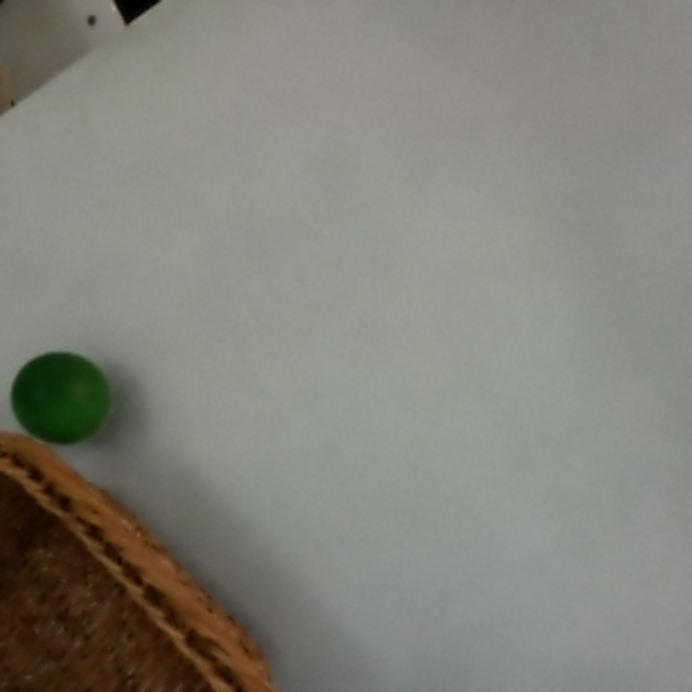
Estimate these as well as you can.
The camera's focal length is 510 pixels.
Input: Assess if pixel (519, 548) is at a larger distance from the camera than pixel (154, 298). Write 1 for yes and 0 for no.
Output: 0
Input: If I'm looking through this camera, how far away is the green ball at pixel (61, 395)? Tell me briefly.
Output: 21.1 cm.
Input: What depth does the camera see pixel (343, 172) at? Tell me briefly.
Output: Its depth is about 25.4 cm.
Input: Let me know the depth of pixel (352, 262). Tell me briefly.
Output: 24.7 cm, roughly.
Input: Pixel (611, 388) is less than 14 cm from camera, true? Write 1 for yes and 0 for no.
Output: 0
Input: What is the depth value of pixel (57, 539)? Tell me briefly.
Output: About 22.3 cm.
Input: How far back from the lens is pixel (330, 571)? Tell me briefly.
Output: It's 22.6 cm away.
